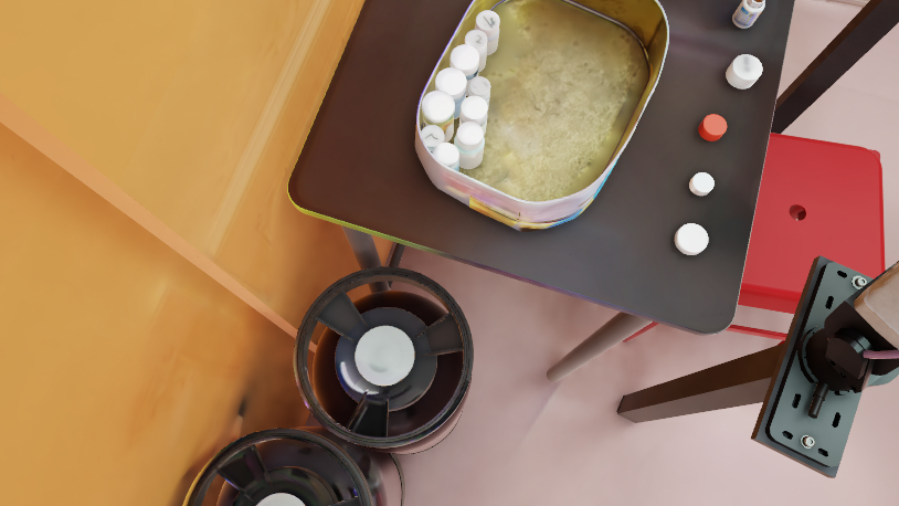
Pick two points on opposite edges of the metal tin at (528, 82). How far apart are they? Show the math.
Actual span ≈ 22.8 cm
Edge pixels: (448, 42), (632, 134)
Span in the image = √((632 - 448)² + (134 - 42)²) = 206 px
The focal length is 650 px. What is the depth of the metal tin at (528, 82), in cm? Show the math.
Depth = focal length × actual span / span in the image = 650 × 22.8 / 206 = 71.9 cm
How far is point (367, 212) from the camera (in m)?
0.72
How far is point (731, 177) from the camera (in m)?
0.73
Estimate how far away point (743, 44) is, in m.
0.78
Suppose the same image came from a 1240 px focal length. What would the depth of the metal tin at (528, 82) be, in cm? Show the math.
Depth = focal length × actual span / span in the image = 1240 × 22.8 / 206 = 137.2 cm
